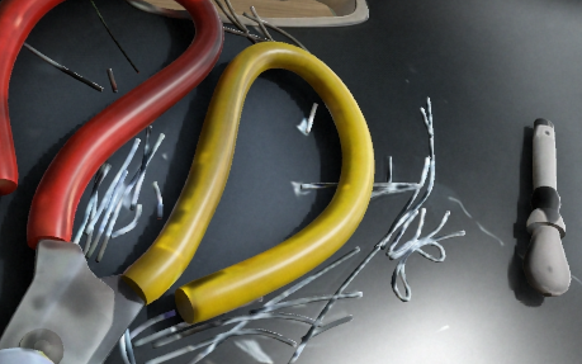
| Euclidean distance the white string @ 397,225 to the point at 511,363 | 5.8 cm |
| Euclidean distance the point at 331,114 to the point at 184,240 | 8.1 cm |
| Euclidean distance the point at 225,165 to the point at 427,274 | 7.9 cm |
